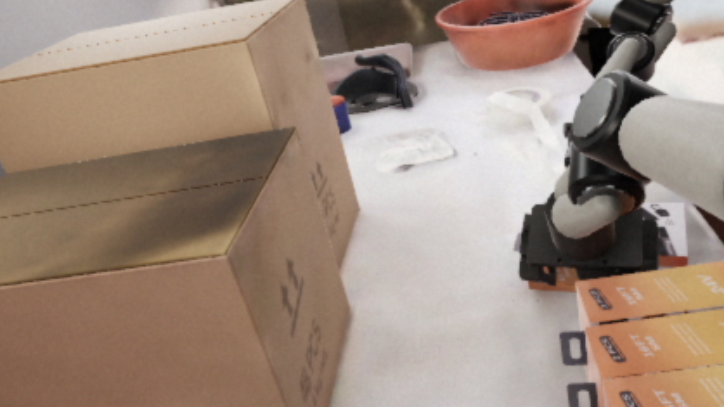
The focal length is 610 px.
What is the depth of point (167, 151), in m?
0.629
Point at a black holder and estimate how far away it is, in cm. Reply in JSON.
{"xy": [394, 80], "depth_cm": 134.3}
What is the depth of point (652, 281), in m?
0.516
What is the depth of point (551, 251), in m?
0.570
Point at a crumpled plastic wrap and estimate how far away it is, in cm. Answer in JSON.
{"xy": [406, 151], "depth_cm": 104.7}
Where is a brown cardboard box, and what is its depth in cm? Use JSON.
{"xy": [115, 324], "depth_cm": 45.9}
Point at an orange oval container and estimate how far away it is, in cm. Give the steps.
Position in the image: (537, 32)
Endpoints: (448, 39), (583, 17)
Size in pixels = sqrt((583 - 448)**2 + (39 - 17)**2) = 137 px
Real size ~ 29.9 cm
Depth = focal length * real size / size in pixels = 610 * 29.9 / 137 = 133.1 cm
